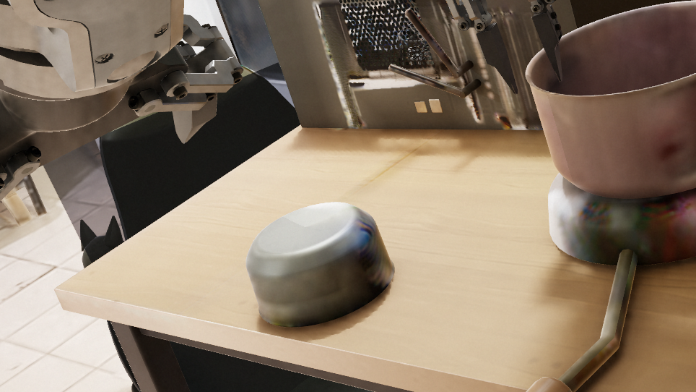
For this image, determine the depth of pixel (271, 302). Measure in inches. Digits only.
41.3
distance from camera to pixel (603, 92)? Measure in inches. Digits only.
42.7
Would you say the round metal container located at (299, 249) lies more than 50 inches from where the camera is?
No.
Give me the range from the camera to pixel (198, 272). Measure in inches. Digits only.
47.7
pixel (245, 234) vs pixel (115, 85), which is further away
pixel (245, 234)
